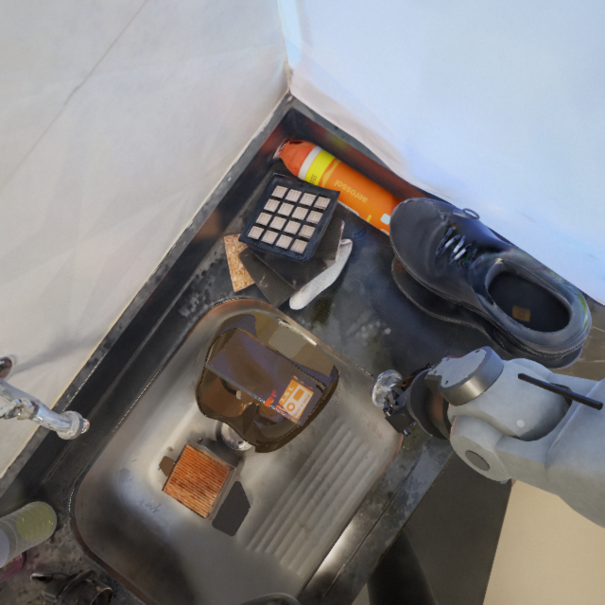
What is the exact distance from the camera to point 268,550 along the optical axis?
0.935 meters

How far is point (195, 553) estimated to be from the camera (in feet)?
3.318

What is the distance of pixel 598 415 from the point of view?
0.352 meters

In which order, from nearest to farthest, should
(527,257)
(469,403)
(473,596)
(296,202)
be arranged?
1. (469,403)
2. (527,257)
3. (296,202)
4. (473,596)

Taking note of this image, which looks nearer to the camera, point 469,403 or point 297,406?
point 469,403

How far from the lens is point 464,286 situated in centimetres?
64.3

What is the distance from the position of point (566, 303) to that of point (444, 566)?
102.8 centimetres

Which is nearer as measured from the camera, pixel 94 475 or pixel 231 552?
pixel 94 475

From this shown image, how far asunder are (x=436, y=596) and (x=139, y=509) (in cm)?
83.9

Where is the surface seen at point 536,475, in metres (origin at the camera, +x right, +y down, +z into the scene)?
(0.170, 0.126, 0.383)

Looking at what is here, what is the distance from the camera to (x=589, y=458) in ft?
1.091

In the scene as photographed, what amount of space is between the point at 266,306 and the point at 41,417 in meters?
0.476

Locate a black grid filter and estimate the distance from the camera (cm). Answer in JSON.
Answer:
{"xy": [281, 230], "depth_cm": 79.2}

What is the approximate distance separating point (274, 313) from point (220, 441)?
0.947 feet

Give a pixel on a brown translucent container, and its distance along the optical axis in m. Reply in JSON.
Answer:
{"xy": [285, 356], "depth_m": 0.991}

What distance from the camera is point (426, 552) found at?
138.7 centimetres

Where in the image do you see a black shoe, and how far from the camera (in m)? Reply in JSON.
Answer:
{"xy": [417, 229], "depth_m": 0.697}

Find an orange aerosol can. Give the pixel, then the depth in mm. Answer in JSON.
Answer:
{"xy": [376, 209], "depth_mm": 790}

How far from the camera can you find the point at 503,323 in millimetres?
628

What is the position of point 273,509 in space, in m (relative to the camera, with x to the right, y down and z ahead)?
(-0.054, 0.389, 0.984)

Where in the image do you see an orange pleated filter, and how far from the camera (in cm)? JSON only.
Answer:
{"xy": [197, 473], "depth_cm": 99.7}

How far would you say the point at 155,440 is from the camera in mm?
1047
